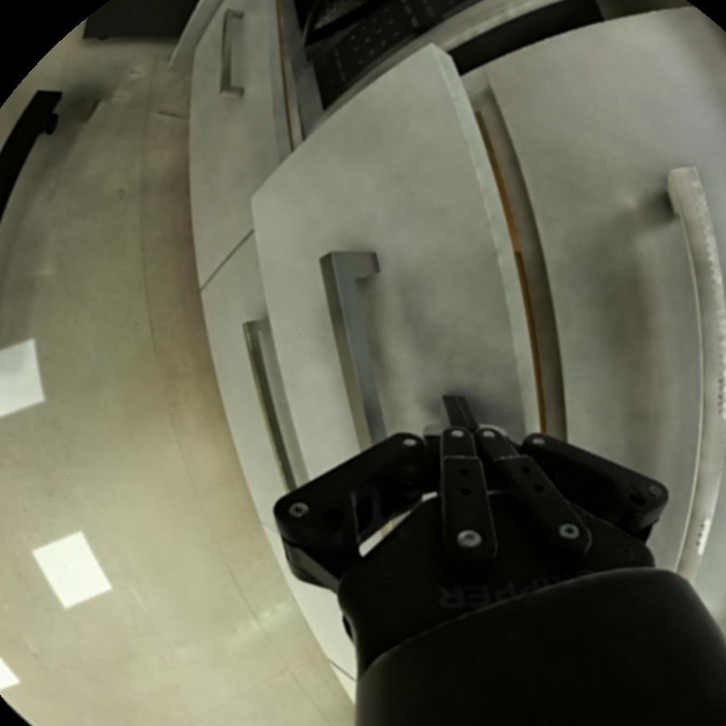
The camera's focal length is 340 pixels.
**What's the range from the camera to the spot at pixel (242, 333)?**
Estimated at 0.455m.

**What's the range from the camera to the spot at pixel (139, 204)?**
Estimated at 0.576m.

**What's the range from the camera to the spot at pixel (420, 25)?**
Estimated at 0.174m.

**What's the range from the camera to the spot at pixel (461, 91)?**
Estimated at 0.136m.

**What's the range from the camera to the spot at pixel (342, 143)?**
Estimated at 0.189m.

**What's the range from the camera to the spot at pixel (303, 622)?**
Estimated at 0.719m.

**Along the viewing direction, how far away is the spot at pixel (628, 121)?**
It's roughly 0.100m from the lens.

